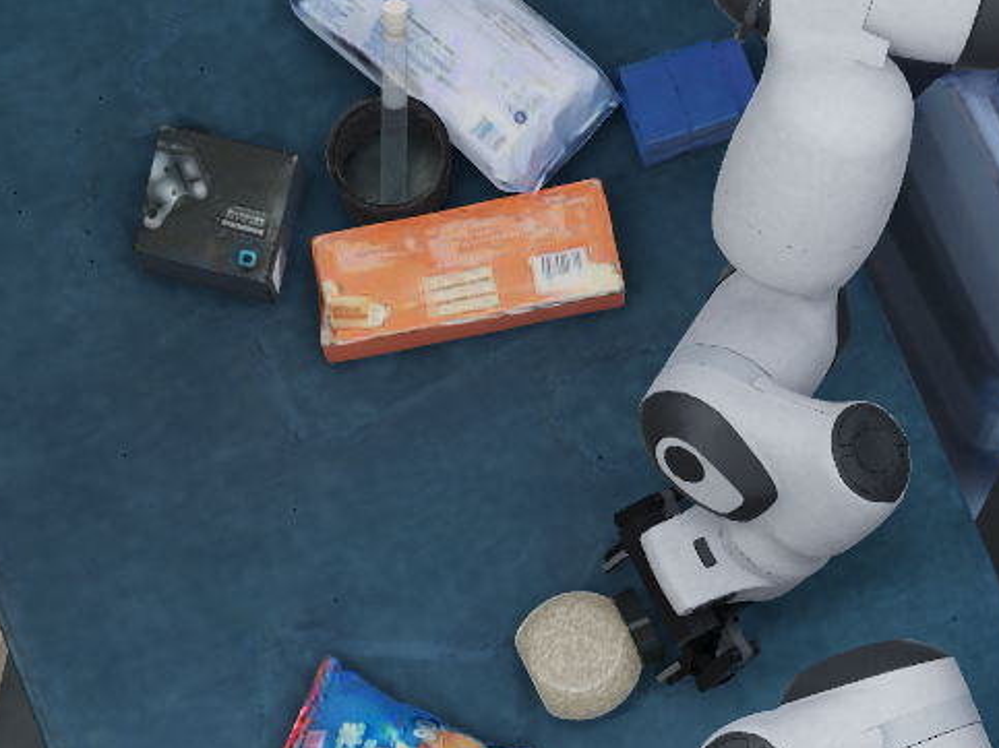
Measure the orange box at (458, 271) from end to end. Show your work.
Real size ~ 22.2 cm
Opposite edges: (320, 299), (613, 241)
Apparent size = sqrt((613 - 320)**2 + (299 - 241)**2) = 299 px
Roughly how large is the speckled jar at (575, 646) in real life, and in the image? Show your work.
Real size ~ 9.1 cm
Opposite edges: (552, 599), (607, 710)
Apparent size = sqrt((607 - 552)**2 + (710 - 599)**2) = 124 px
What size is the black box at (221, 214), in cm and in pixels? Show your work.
Real size ~ 11.8 cm
Opposite edges: (145, 197), (293, 231)
Apparent size = sqrt((293 - 145)**2 + (231 - 197)**2) = 152 px
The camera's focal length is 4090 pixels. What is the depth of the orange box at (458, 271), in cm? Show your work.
Depth = focal length * real size / apparent size = 4090 * 22.2 / 299 = 303.7 cm
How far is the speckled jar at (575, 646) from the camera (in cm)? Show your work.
Depth = focal length * real size / apparent size = 4090 * 9.1 / 124 = 300.2 cm
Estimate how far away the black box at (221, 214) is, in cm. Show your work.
Depth = focal length * real size / apparent size = 4090 * 11.8 / 152 = 317.5 cm
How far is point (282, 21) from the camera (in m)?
3.134
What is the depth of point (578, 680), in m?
2.968
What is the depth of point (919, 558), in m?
3.044
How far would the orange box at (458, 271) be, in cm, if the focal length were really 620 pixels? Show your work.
Depth = focal length * real size / apparent size = 620 * 22.2 / 299 = 46.0 cm
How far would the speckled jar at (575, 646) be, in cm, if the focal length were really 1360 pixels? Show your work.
Depth = focal length * real size / apparent size = 1360 * 9.1 / 124 = 99.8 cm
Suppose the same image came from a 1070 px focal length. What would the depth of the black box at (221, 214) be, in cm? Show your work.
Depth = focal length * real size / apparent size = 1070 * 11.8 / 152 = 83.1 cm
